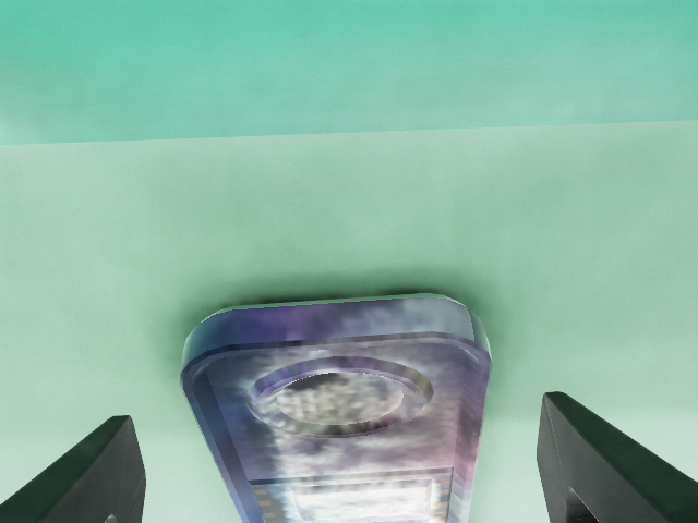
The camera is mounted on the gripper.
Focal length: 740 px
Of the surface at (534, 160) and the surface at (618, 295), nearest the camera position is the surface at (534, 160).
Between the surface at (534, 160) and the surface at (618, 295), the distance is 3 cm.
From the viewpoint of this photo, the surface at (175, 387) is 13 cm away.
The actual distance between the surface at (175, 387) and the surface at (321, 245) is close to 4 cm.
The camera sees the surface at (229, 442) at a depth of 13 cm.
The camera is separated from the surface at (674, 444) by 15 cm.
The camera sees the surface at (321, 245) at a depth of 10 cm.
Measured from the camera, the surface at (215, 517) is 17 cm away.
